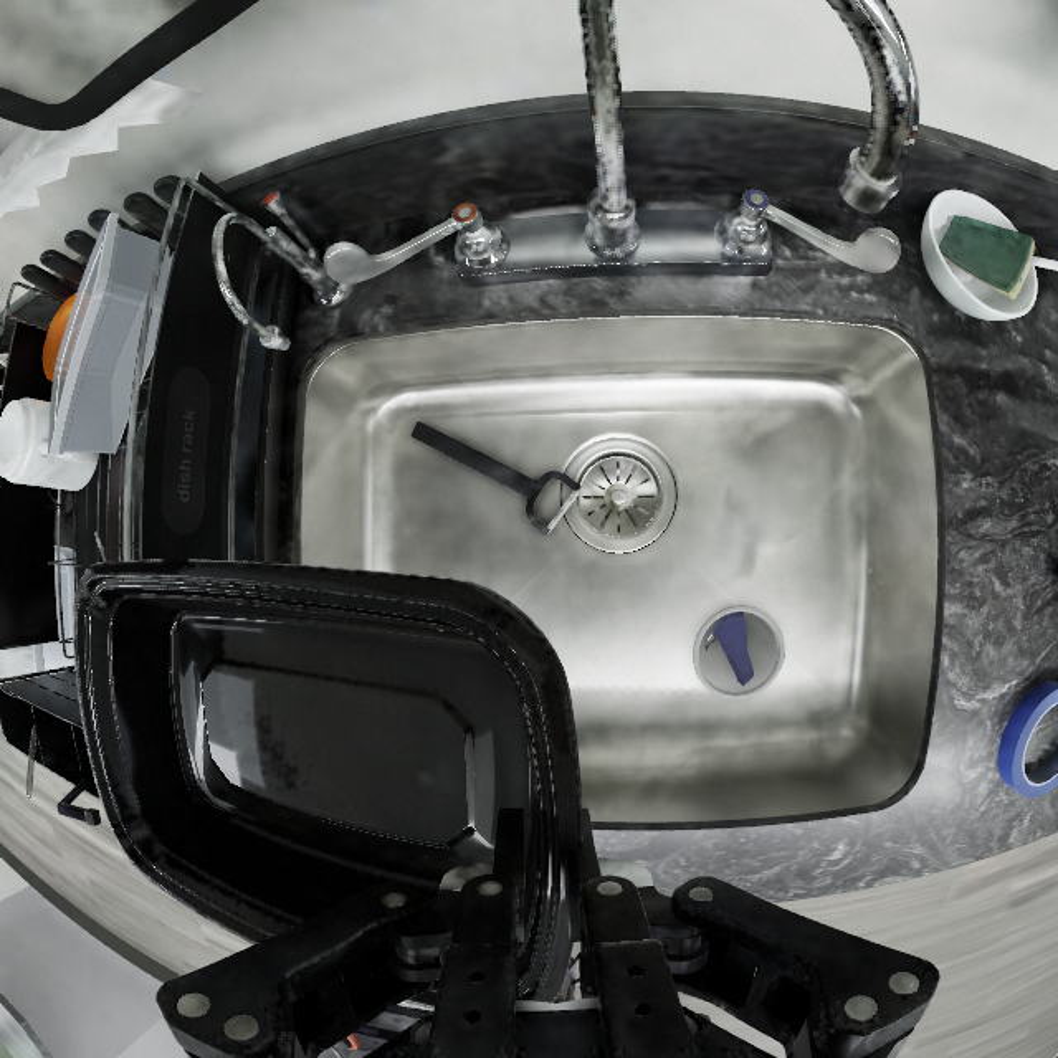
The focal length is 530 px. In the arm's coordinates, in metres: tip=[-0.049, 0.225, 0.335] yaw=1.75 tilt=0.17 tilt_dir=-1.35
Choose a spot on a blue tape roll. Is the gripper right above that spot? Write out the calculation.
Blue tape roll: pixel (1015, 736)
Spot straight below the gripper: (599, 626)
Error right in the picture ≈ 0.374 m
Error up in the picture ≈ -0.083 m
Picture right, in the arm's axes = (cos(yaw), sin(yaw)) = (cos(1.75), sin(1.75)) = (-0.178, 0.984)
Picture up, in the arm's axes = (-sin(yaw), cos(yaw)) = (-0.984, -0.178)
Move = error right * picture right + error up * picture up = 0.374 * (-0.178, 0.984) + (-0.083) * (-0.984, -0.178) = (0.015, 0.383) m
Goal = tip + move = (-0.049, 0.225) + (0.015, 0.383) = (-0.034, 0.608) m
Length of the move = sqrt(0.015^2 + 0.383^2) = 0.383 m
Lined up (within 0.02 m)? 0.383 >= 0.02, so no
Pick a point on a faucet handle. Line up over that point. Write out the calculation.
Faucet handle: pixel (860, 253)
Spot straight below the gripper: (599, 626)
Error right in the picture ≈ 0.187 m
Error up in the picture ≈ 0.269 m
Picture right, in the arm's axes = (cos(yaw), sin(yaw)) = (cos(1.75), sin(1.75)) = (-0.178, 0.984)
Picture up, in the arm's axes = (-sin(yaw), cos(yaw)) = (-0.984, -0.178)
Move = error right * picture right + error up * picture up = 0.187 * (-0.178, 0.984) + 0.269 * (-0.984, -0.178) = (-0.298, 0.136) m
Goal = tip + move = (-0.049, 0.225) + (-0.298, 0.136) = (-0.347, 0.361) m
Length of the move = sqrt((-0.298)^2 + 0.136^2) = 0.328 m
Lined up before the move (within 0.02 m)? 0.328 >= 0.02, so no
